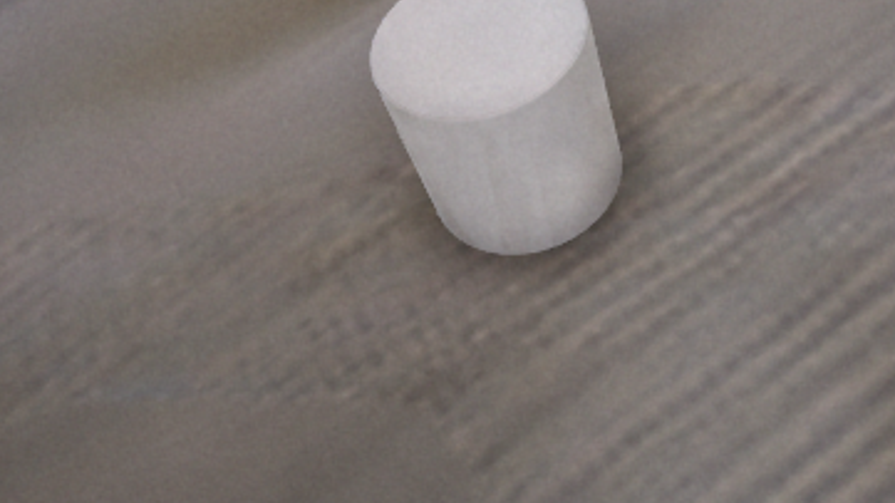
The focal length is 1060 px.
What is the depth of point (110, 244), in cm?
16.5
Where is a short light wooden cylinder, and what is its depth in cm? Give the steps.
Pixel: (529, 149)
Edge pixels: (404, 141), (602, 75)
Apparent size = sqrt((602 - 404)^2 + (141 - 75)^2) = 209 px
Physical size: about 2.7 cm
Distance from the camera = focal length * physical size / apparent size = 1060 * 2.7 / 209 = 13.7 cm
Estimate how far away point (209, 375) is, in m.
0.15
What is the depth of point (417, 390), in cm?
14.0
